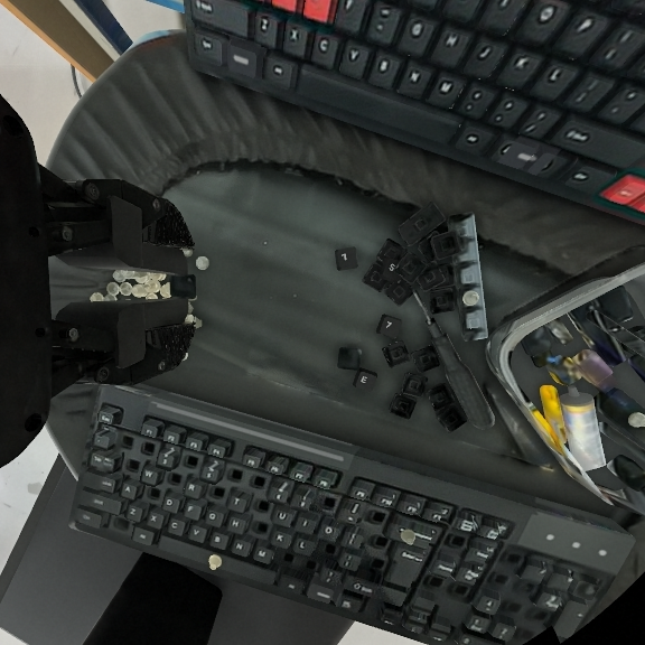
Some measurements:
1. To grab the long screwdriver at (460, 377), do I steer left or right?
right
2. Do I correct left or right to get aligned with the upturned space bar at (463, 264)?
right
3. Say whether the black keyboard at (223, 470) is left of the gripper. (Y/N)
N
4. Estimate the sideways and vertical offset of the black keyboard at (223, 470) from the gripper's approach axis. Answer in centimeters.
right 1.9 cm / down 15.0 cm
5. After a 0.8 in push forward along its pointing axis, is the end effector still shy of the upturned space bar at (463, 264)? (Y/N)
Y
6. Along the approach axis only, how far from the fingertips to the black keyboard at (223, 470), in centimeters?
about 1.8 cm
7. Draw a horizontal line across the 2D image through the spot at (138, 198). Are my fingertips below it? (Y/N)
Y
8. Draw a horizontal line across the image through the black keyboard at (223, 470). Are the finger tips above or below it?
above
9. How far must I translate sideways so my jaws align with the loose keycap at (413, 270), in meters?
right 0.162 m
